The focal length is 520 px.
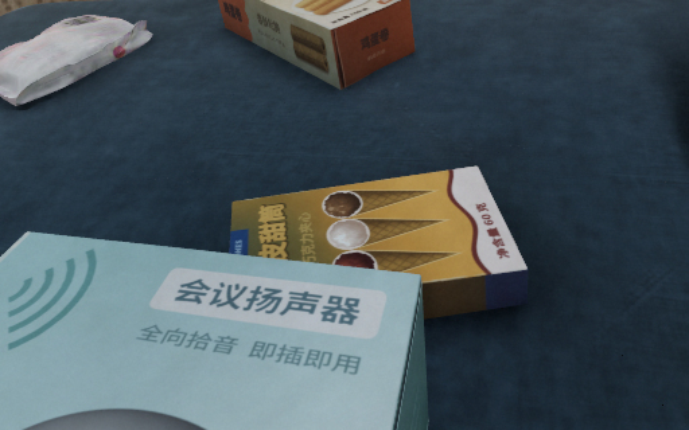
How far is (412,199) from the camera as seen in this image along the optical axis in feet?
0.966

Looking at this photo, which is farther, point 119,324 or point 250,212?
point 250,212

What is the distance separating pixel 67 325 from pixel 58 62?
0.441 metres

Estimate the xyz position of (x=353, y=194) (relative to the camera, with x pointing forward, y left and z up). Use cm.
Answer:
(30.5, -0.5, 1.2)

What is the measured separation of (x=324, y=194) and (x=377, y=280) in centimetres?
14.6

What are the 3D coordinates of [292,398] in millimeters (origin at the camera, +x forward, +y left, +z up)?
(141, 14, -50)

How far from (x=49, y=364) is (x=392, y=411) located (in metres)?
0.106

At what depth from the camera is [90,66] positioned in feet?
1.798

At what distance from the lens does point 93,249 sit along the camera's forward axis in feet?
0.648

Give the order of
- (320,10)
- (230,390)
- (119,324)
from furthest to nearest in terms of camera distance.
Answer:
(320,10) → (119,324) → (230,390)

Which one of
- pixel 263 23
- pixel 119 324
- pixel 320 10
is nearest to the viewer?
pixel 119 324

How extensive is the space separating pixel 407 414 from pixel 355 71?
35.1 cm

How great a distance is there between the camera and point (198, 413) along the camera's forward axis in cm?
14.1

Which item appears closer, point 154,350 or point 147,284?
point 154,350

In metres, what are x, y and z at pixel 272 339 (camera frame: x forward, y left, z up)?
(0.156, 0.022, -0.037)

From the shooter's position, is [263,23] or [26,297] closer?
[26,297]

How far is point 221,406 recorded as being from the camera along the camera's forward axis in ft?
0.465

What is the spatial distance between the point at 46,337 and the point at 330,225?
0.152 meters

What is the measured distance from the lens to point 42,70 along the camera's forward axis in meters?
0.510

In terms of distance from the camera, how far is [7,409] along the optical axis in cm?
15.0

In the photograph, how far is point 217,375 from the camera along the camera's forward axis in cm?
14.9

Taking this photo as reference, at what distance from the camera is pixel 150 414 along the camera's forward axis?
0.468 feet

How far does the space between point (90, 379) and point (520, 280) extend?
188mm
